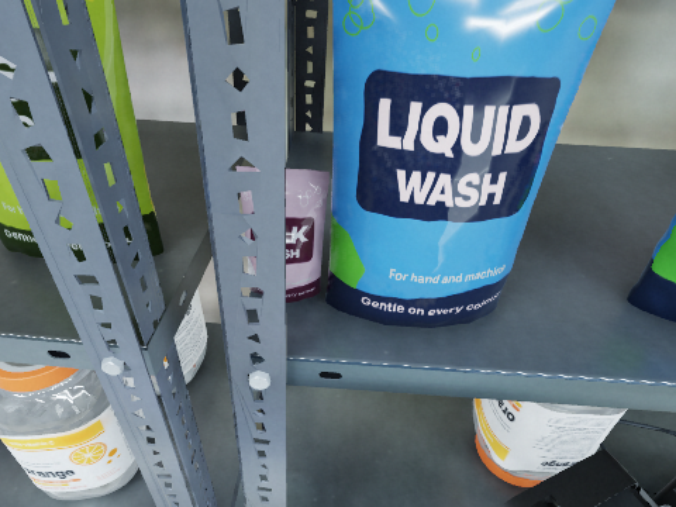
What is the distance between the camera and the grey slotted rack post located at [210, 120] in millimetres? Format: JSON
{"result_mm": 189}
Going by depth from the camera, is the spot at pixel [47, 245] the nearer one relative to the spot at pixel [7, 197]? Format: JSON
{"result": true}
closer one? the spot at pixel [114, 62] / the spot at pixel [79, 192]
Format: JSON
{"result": "spot at pixel [79, 192]"}
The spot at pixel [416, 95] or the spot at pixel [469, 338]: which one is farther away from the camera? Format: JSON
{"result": "spot at pixel [469, 338]"}
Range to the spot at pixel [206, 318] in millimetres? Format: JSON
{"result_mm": 1355}
